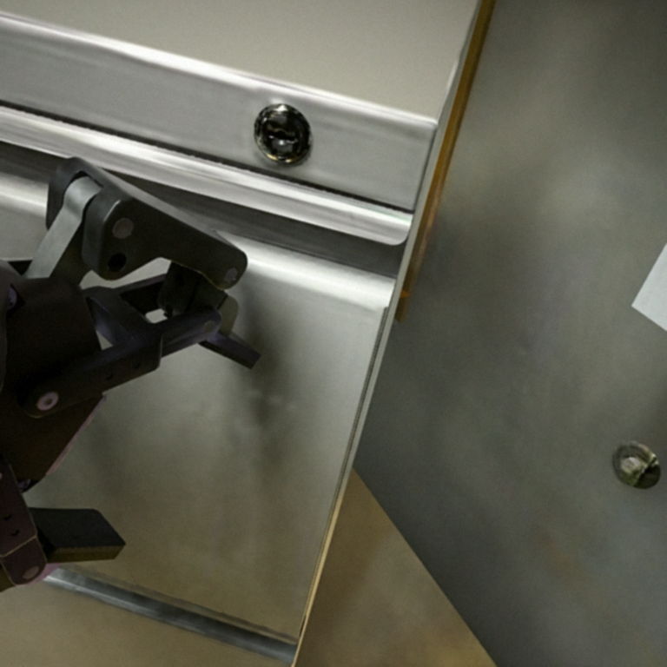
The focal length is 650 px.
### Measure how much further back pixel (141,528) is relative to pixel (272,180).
Just about 15.0 cm.

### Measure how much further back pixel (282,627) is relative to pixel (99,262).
Just about 23.4 cm.

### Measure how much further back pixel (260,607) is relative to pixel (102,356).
Just about 21.0 cm.

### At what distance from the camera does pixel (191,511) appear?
Pixel (191,511) sits about 34.7 cm away.

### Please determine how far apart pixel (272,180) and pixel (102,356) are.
They're about 8.3 cm apart.

